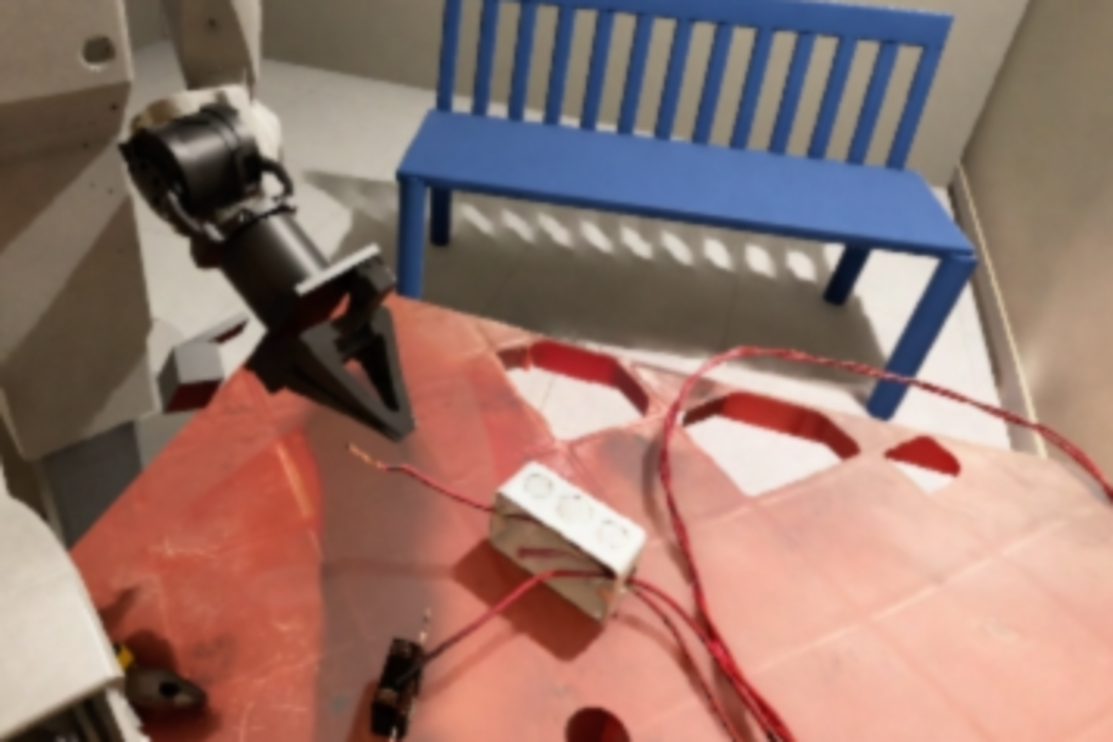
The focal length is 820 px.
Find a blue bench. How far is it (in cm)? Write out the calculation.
Pixel: (843, 207)
Opposite edges: (424, 116), (938, 197)
Apparent span = sqrt((938 - 424)**2 + (197 - 116)**2) = 520 px
Real span ~ 126.1 cm
Distance = focal length * real span / apparent span = 820 * 126.1 / 520 = 198.8 cm
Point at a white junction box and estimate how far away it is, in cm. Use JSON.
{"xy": [575, 512], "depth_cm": 60.2}
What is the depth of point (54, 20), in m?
0.719
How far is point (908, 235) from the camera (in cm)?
176.7
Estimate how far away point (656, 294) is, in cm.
229.3
